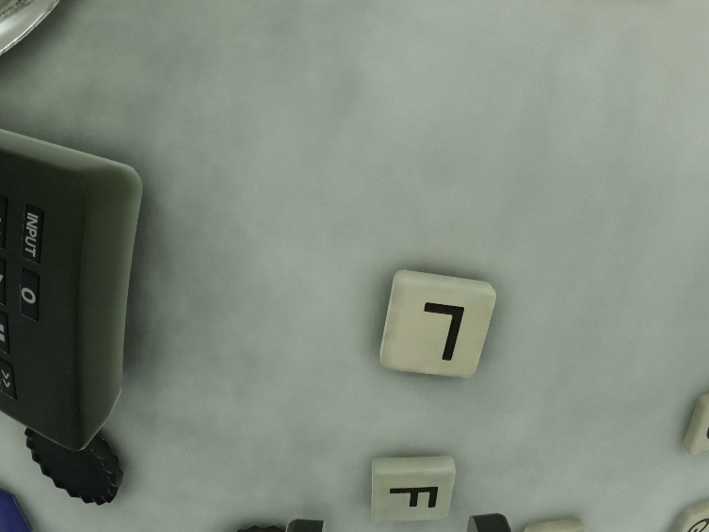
What's the camera's distance to the spot at pixel [649, 198]?
A) 9 millimeters B) 37 millimeters C) 18 millimeters D) 74 millimeters
Answer:
D)
Give me the depth of the spot at pixel [270, 137].
A) 73 millimeters B) 19 millimeters C) 38 millimeters
Answer:
A)
please estimate depth for the spot at pixel [464, 333]
A) 78 millimeters B) 156 millimeters
Answer:
A)
The spot at pixel [350, 30] — depth?
A) 144 millimeters B) 67 millimeters C) 99 millimeters D) 46 millimeters
Answer:
B)
